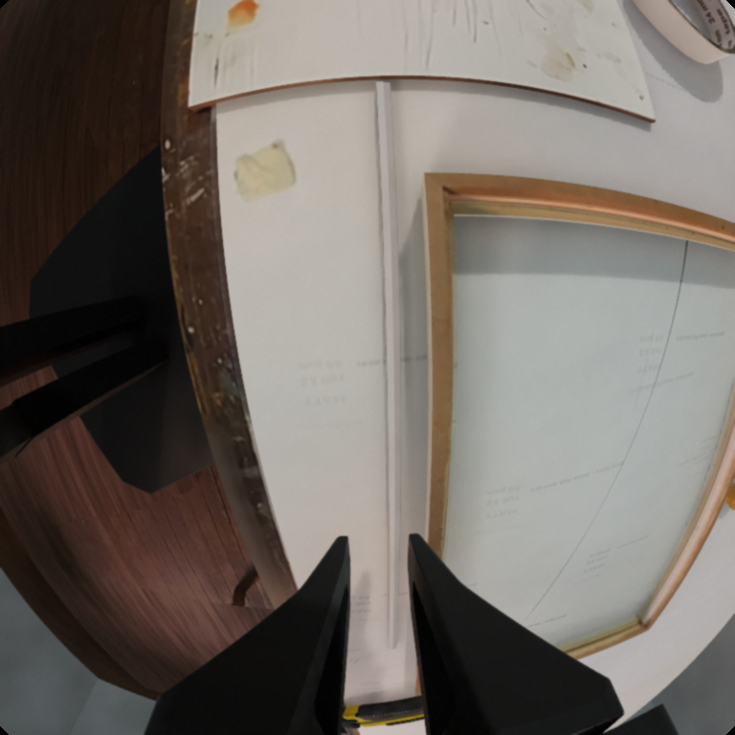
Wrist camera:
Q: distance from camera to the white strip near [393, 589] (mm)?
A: 161
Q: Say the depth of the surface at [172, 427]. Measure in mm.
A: 648
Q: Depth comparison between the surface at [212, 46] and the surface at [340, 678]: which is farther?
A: surface at [212, 46]
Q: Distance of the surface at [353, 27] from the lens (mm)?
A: 90
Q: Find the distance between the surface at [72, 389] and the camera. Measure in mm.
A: 357
